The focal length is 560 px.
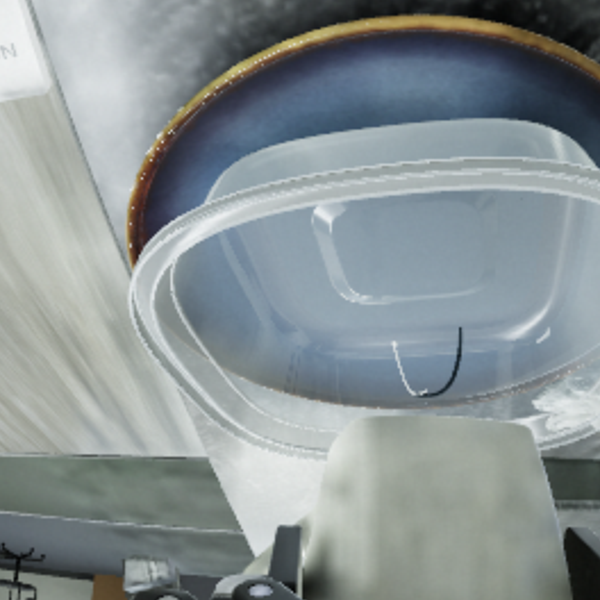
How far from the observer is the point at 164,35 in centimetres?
16.3

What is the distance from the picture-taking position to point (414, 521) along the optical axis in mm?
126

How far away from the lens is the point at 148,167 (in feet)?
0.572

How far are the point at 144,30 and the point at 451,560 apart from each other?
17.4 centimetres

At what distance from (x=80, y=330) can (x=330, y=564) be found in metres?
1.910

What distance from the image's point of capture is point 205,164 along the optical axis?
0.621ft

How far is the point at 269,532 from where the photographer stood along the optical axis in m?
0.653

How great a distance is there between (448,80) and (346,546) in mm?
135

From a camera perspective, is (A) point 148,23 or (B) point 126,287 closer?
(A) point 148,23

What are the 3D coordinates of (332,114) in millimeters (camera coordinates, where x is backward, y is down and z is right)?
(-174, -60, 10)

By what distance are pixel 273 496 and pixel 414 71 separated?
456 mm

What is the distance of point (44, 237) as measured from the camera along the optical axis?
1.491m

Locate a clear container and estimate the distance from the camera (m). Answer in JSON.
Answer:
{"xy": [287, 360], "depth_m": 0.265}

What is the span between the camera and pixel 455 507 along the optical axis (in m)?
0.128

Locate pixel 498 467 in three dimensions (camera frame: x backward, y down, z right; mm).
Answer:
(-138, 42, 53)

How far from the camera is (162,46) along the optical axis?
0.166 m
